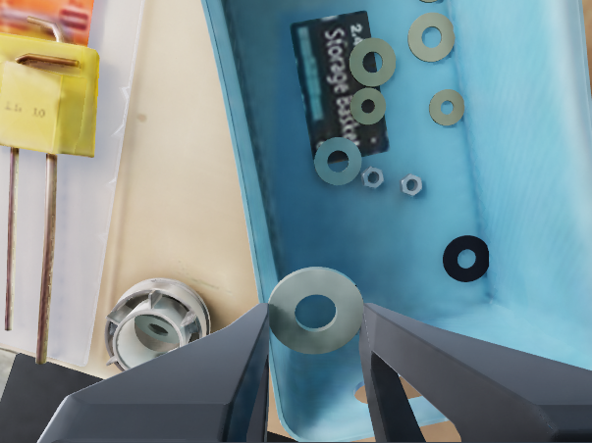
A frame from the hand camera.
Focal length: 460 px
(1) Could you work out the distance between the large grey washer seen at (281,313) and the surface at (373,285)? Use inches. Digits only.
Solution: 5.0
(2) Depth check: which is nearer the camera, the black washer seen at (481,253) or the large grey washer seen at (281,313)?
Solution: large grey washer
(3) how far the small olive washer seen at (361,115) from the yellow block seen at (54,89)
Use inches. Digits only.
Solution: 5.6
(4) Work out how far the small olive washer seen at (361,115) is from the camera's viewpoint. Use inches. Digits only.
Solution: 9.1
(5) Where along the depth axis is the yellow block seen at (54,89), counting from the camera? Use inches. Digits only.
Solution: 8.0
(6) In three-dimensional space, how far apart are the black washer seen at (481,253) and the surface at (345,93)? Use inches. Digits only.
Solution: 4.2
